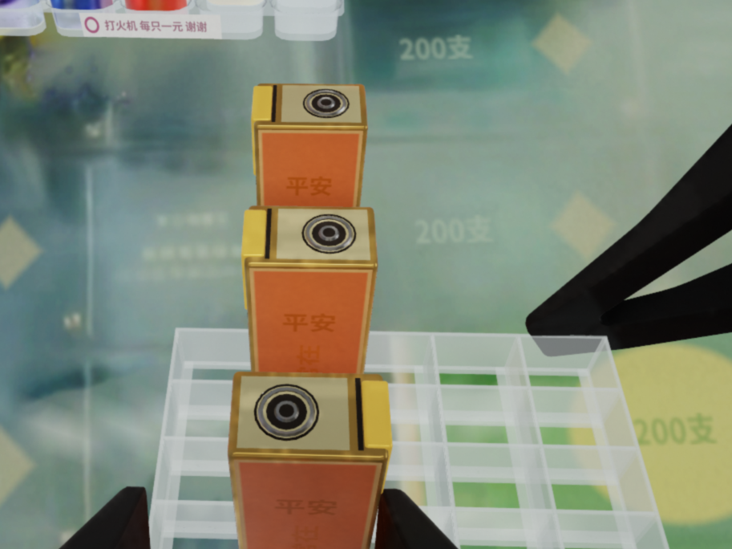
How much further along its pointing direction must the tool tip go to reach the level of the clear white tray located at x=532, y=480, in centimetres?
About 4.5cm.
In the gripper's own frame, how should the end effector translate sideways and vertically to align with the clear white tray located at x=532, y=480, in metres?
Shift 0.055m to the right and 0.029m down.
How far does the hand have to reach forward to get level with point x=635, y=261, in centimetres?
Estimated 6.0cm.
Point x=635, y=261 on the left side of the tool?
Nope
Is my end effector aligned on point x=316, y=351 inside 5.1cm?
Yep
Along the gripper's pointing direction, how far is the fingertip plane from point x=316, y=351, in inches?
Estimated 0.6in.
